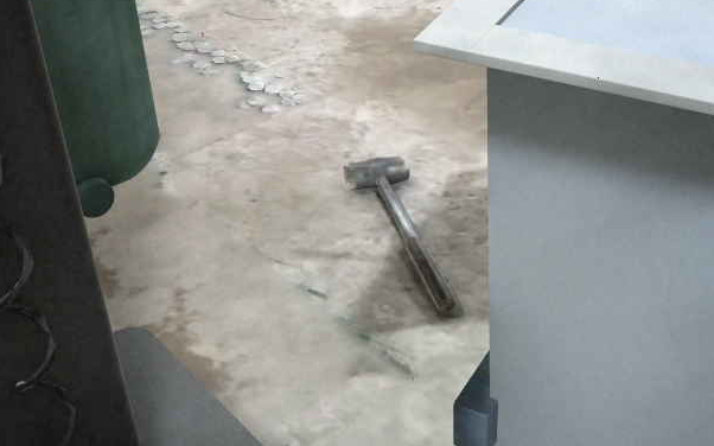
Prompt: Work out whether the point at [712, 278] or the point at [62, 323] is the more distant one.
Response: The point at [62, 323]

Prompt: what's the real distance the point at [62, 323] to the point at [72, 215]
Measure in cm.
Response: 9.2 cm

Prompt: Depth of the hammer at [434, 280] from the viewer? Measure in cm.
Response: 133.8 cm

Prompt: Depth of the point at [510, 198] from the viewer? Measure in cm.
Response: 60.4 cm

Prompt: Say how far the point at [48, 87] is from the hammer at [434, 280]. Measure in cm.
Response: 69.0 cm

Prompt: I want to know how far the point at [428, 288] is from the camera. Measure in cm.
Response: 134.2 cm

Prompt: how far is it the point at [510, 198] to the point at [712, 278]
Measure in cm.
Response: 11.6 cm

